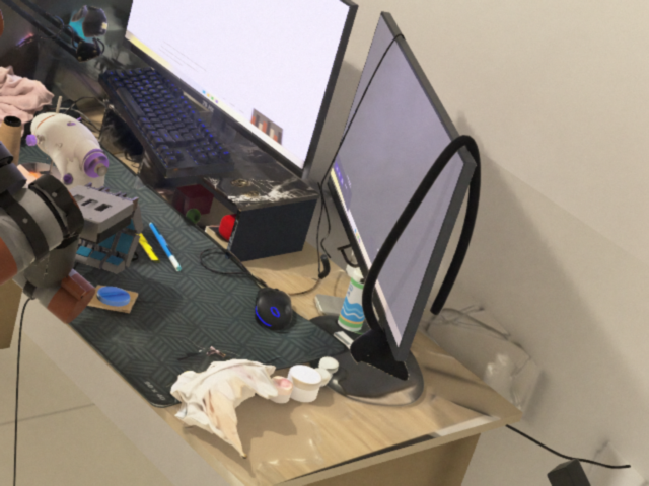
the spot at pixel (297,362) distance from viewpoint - 2.6 meters
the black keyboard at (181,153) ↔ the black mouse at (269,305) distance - 0.3 meters
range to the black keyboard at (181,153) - 2.9 meters
